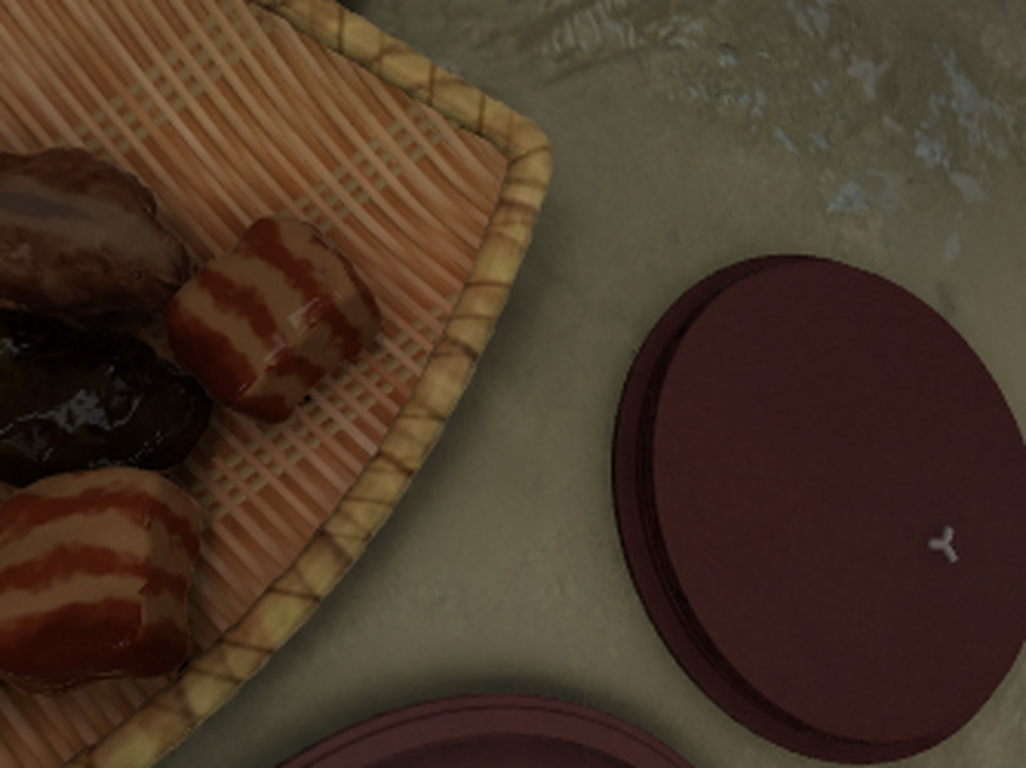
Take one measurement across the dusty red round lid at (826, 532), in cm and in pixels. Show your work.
True size ≈ 13.7 cm
Endpoints: (826, 258), (826, 761)
Size in pixels = 761 − 258 = 503 px
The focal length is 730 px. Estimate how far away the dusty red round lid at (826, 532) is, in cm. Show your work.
Distance = focal length × true size / size in pixels = 730 × 13.7 / 503 = 19.9 cm
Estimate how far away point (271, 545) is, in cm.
13.1
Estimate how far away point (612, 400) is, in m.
0.19
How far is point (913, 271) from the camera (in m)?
0.24
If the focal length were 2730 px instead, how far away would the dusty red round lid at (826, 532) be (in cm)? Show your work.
Distance = focal length × true size / size in pixels = 2730 × 13.7 / 503 = 74.4 cm
